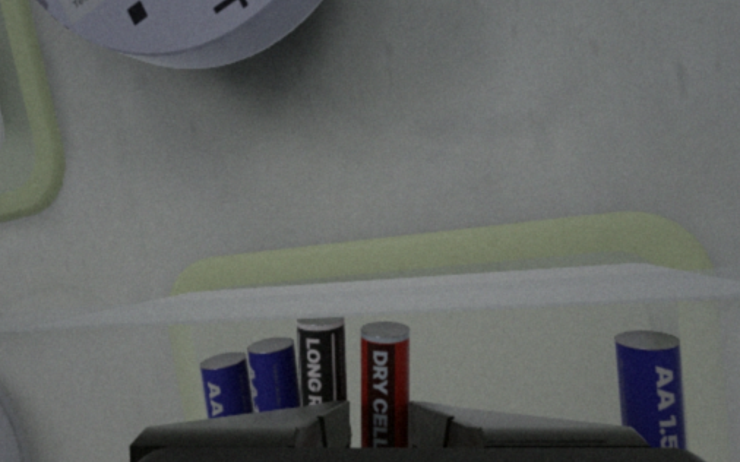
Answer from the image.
### The red battery at (385, 385) — depth?
0.13 m

### I'm checking: pixel (566, 5) further than 0.3 m from the camera?
nope

### Give the 3D distance separating pixel (429, 413) and the red battery at (385, 385).
0.04 m

